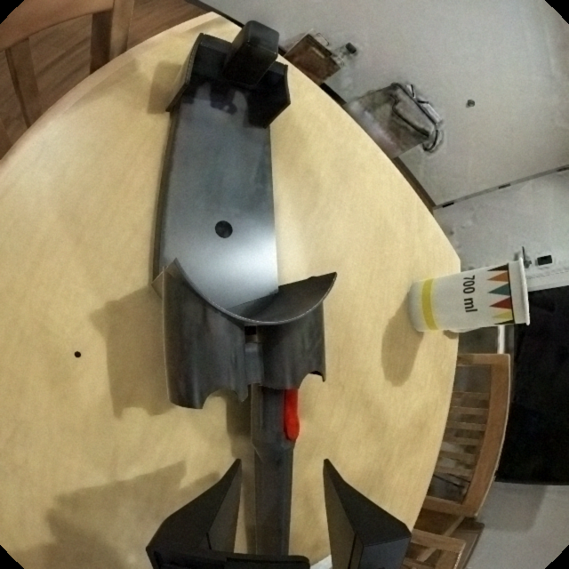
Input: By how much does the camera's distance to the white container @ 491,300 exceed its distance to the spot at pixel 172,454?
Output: 11.0cm
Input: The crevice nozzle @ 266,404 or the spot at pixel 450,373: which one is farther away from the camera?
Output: The spot at pixel 450,373
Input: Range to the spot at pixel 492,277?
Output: 26.5cm
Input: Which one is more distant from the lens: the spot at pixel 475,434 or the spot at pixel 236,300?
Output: The spot at pixel 475,434
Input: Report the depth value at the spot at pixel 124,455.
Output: 13.0cm
